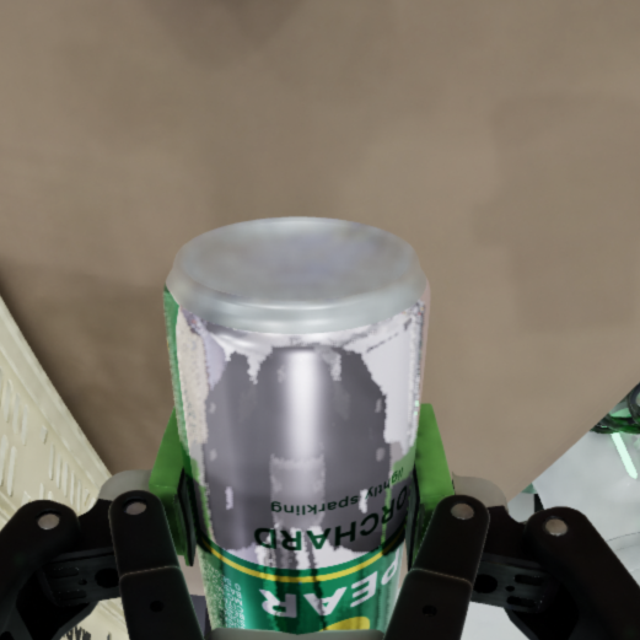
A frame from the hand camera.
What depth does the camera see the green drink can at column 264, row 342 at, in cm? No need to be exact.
10 cm
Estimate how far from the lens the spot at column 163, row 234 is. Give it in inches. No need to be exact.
11 in
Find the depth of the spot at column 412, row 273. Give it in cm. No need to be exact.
11 cm
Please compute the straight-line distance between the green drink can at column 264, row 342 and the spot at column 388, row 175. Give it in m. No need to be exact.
0.17 m
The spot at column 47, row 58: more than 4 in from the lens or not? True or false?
true
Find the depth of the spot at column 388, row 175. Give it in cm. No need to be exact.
25 cm
